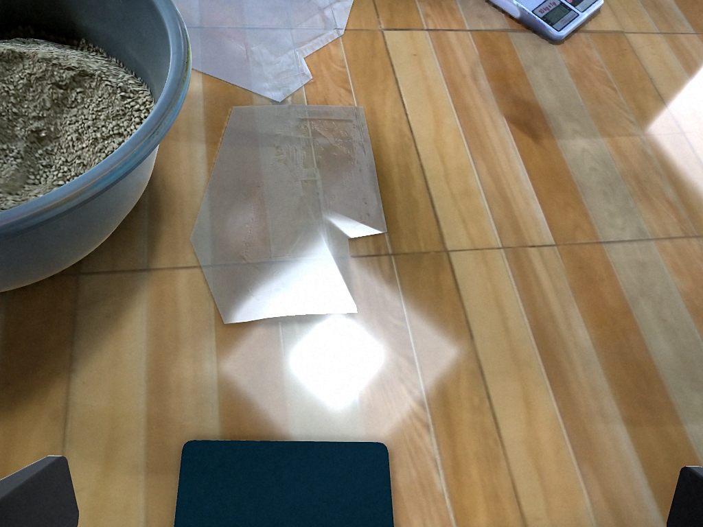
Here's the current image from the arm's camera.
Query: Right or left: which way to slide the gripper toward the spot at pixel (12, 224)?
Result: Left
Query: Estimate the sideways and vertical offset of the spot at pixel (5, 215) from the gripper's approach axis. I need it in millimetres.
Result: 262 millimeters to the left and 74 millimeters down
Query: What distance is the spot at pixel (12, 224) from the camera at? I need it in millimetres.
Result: Around 458 millimeters
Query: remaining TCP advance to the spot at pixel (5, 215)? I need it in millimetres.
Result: Around 349 millimeters
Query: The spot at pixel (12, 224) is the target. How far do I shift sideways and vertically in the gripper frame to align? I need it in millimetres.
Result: 255 millimeters to the left and 80 millimeters down
